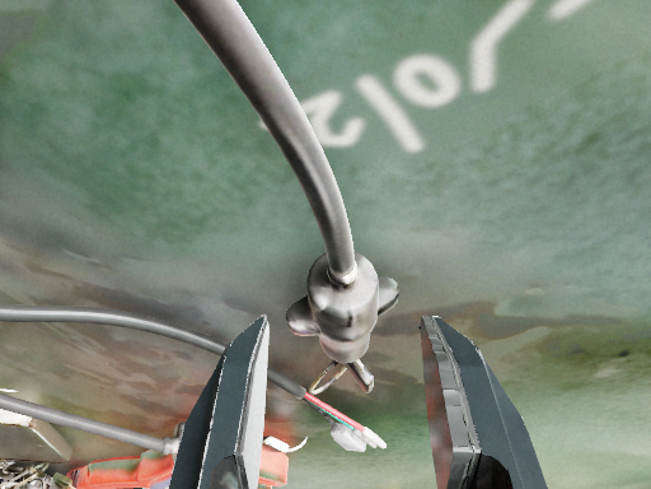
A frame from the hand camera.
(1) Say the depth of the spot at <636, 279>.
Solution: 18.0 cm
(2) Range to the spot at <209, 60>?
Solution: 12.2 cm
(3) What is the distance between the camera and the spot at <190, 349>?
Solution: 23.7 cm
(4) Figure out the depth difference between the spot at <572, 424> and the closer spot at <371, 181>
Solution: 13.7 cm
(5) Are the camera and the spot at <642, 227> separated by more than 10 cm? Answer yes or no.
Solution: yes
